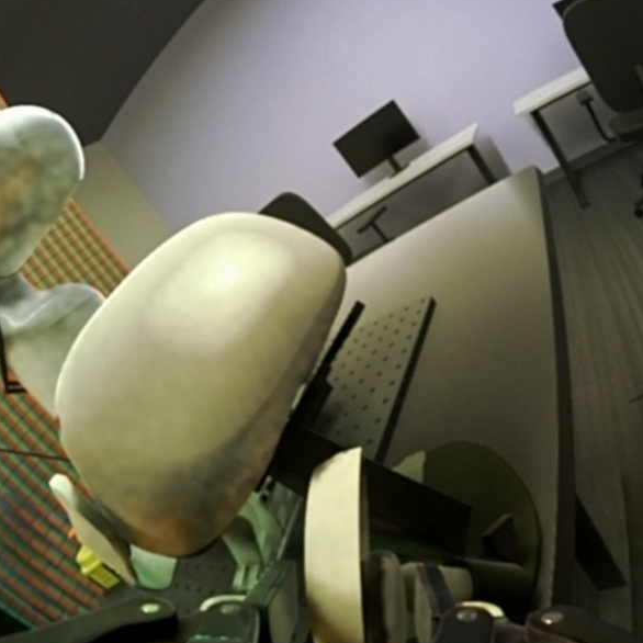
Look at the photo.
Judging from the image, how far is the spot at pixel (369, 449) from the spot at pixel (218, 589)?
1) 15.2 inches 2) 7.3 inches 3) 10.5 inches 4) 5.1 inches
2
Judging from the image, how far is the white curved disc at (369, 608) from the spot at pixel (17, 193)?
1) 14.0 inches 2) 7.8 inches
1
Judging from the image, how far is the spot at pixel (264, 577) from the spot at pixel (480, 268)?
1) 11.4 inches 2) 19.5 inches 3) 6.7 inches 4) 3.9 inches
2
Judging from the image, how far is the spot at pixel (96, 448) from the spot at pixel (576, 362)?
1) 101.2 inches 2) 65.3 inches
2
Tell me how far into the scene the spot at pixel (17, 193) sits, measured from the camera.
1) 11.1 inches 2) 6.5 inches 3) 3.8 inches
1
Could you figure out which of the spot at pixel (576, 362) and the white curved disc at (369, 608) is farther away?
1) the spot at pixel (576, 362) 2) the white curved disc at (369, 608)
1
